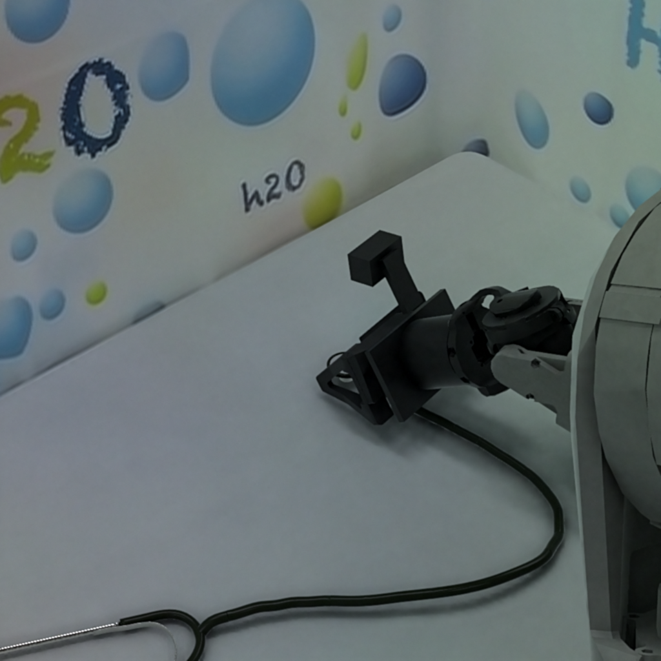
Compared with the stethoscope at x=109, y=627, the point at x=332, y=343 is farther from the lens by 0.263 metres.
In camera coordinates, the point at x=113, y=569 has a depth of 1.168 metres.
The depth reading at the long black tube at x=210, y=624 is 1.108 metres.
